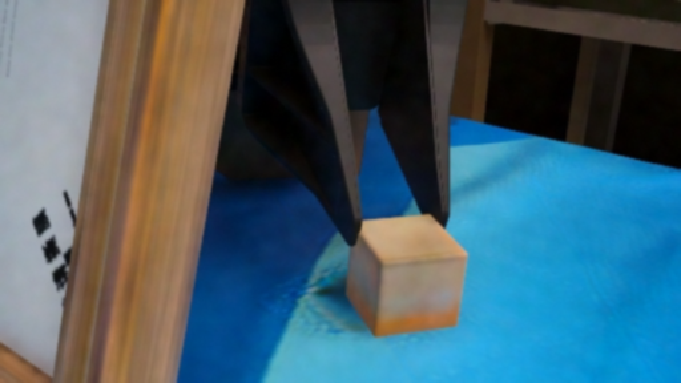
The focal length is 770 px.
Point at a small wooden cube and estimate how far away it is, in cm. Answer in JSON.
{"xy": [387, 263], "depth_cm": 23.8}
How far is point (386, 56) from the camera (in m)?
0.310
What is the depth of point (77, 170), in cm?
17.1
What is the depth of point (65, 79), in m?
0.173
